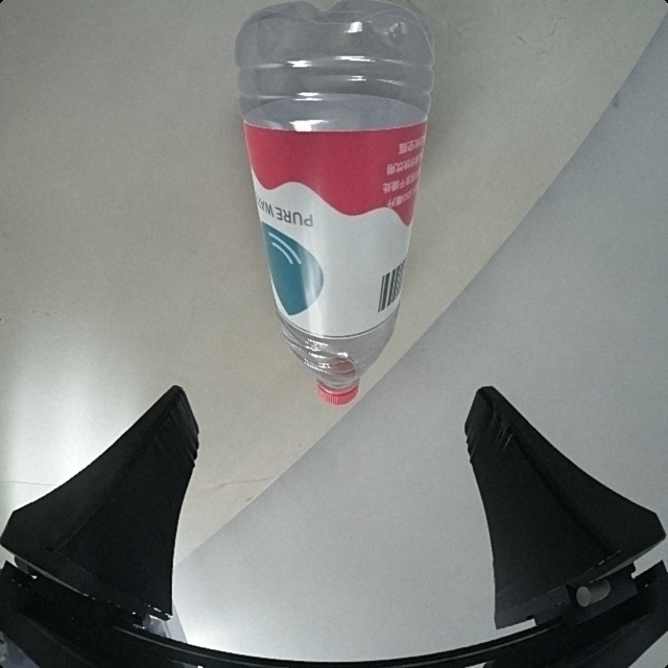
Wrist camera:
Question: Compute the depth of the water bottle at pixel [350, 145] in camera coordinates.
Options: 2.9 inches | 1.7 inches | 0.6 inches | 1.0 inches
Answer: 2.9 inches

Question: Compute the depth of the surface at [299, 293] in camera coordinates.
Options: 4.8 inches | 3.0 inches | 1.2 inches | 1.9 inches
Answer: 4.8 inches

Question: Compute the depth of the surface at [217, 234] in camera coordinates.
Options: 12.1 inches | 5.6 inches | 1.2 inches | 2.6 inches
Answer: 5.6 inches

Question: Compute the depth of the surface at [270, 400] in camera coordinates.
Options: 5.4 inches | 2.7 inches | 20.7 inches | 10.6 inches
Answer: 10.6 inches

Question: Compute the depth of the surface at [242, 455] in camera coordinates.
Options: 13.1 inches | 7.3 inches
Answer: 13.1 inches

